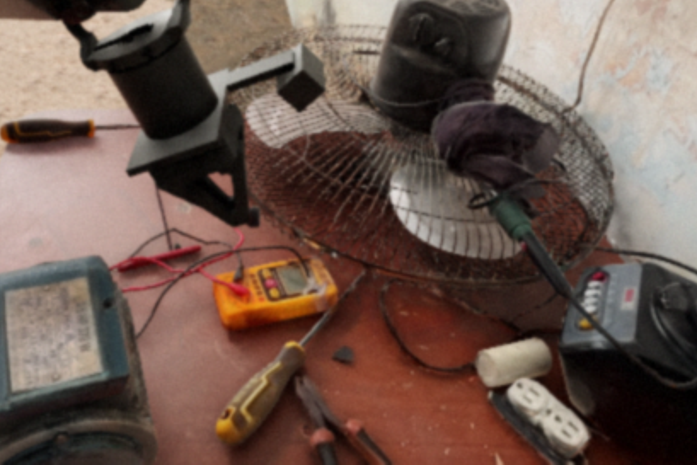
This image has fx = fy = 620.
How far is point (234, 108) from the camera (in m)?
0.462
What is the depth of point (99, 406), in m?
0.360
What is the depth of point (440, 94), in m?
0.619
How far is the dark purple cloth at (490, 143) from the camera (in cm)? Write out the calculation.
Physical size ≈ 11.4 cm
Edge pixels: (434, 120), (548, 167)
Size in the image = √((548 - 434)² + (167 - 120)²) = 123 px
Distance from the camera = focal length × physical size / size in the image = 620 × 11.4 / 123 = 57.5 cm
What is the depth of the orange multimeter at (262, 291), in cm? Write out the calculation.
Physical size ≈ 11.0 cm
Edge pixels: (214, 301), (332, 278)
Size in the image = √((332 - 214)² + (301 - 278)²) = 120 px
Distance from the camera = focal length × physical size / size in the image = 620 × 11.0 / 120 = 56.8 cm
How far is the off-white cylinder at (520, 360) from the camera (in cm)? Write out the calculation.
Physical size ≈ 6.3 cm
Edge pixels: (477, 371), (550, 353)
Size in the image = √((550 - 477)² + (371 - 353)²) = 75 px
Distance from the camera = focal length × physical size / size in the image = 620 × 6.3 / 75 = 52.1 cm
